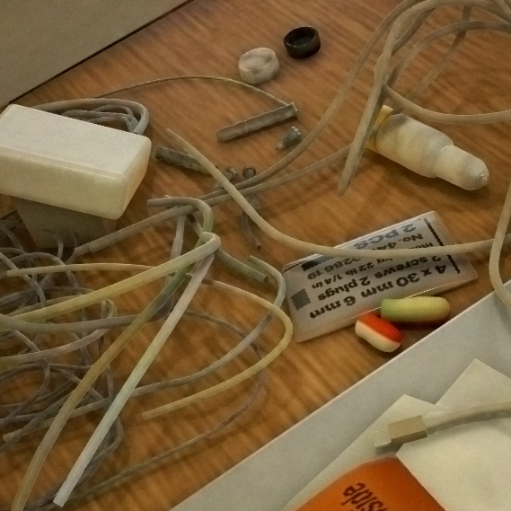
How wide should I open the fingers to get around the small whitish cylinder? Reply in plain English.

Probably around 2.2cm.

Quick one: depth of the white rectangular adapter at (62,167)? Reply in plain English.

Roughly 57.0cm.

How much distance separates the camera from the small whitish cylinder? Reply in plain English.

Its depth is about 66.7cm.

how far away is the loose sheet at (495,477) from the camera in this shot
Reply in plain English.

Depth: 42.8cm.

